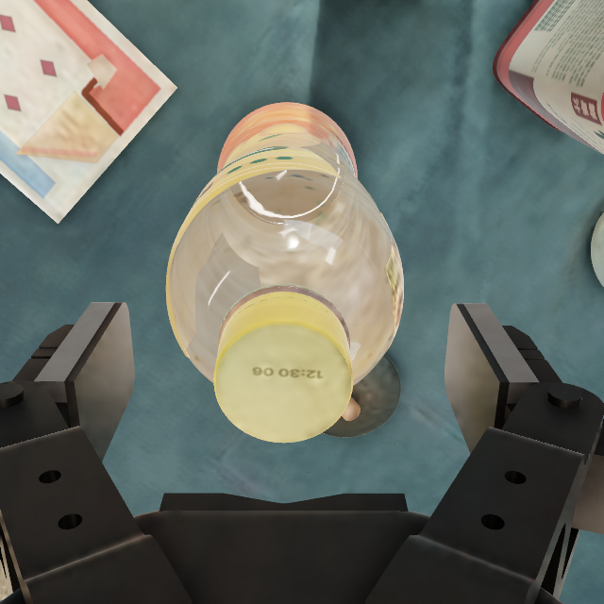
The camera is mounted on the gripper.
> Estimate the camera's range to the spot at pixel 91,533. [millimeters]
72
> closer to camera: the spot at pixel 131,474 or the spot at pixel 84,243?
spot at pixel 84,243
> What's the camera depth reading for the spot at pixel 14,572? [millimeters]
88
> Does the camera see the spot at pixel 259,452 at a greater distance than the spot at pixel 145,168?
yes
> Camera distance of the spot at pixel 63,121? [millimeters]
335
> Estimate the distance that separates the spot at pixel 91,533 and the spot at pixel 84,243. [millimeters]
309
